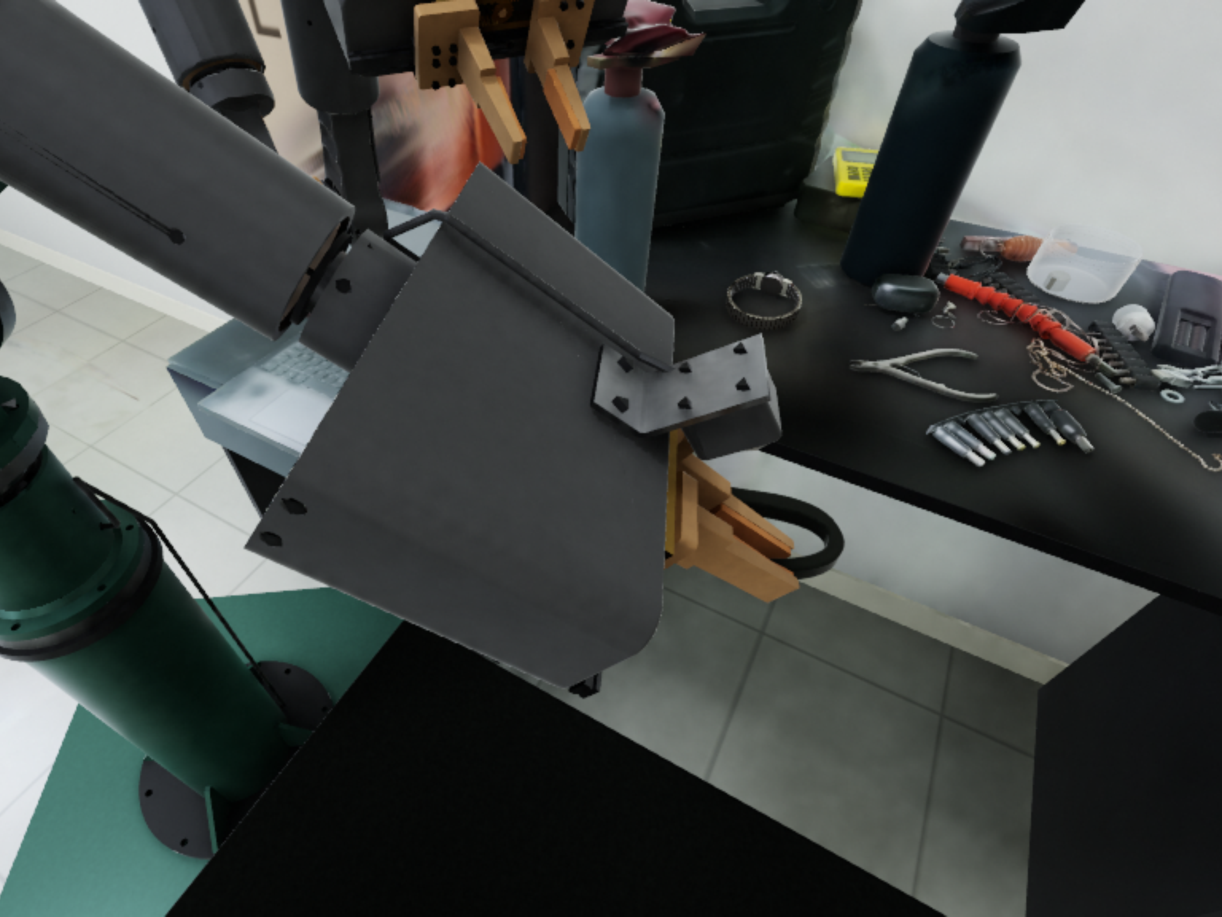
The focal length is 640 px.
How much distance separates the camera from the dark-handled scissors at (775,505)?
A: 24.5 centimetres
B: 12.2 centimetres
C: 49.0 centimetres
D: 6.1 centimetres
A
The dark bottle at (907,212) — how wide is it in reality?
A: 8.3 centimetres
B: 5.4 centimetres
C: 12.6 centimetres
A
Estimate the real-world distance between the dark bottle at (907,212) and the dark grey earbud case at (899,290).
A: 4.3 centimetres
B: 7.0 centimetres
B
